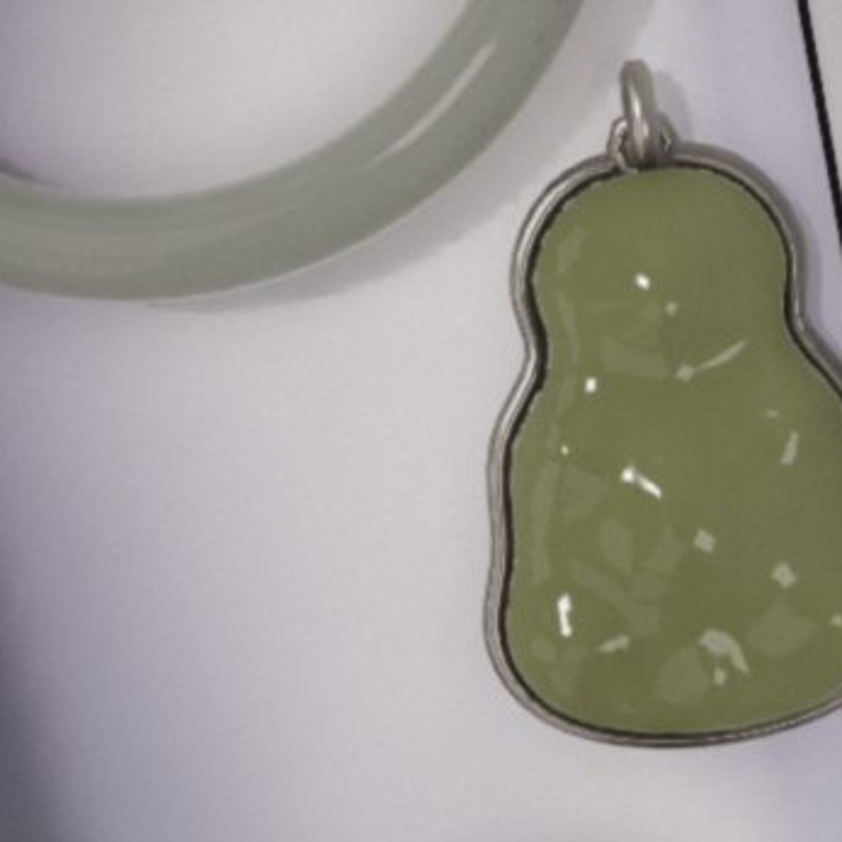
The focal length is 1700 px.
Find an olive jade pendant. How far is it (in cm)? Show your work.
Position in the image: (685, 391)
Edge pixels: (700, 143), (700, 746)
Apparent span = 746 - 143 = 603 px
Actual span ~ 4.4 cm
Distance = focal length * actual span / apparent span = 1700 * 4.4 / 603 = 12.4 cm
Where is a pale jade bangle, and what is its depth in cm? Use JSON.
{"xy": [498, 71], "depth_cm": 11.2}
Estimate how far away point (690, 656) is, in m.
0.123
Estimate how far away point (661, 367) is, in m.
0.119
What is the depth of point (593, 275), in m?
0.118
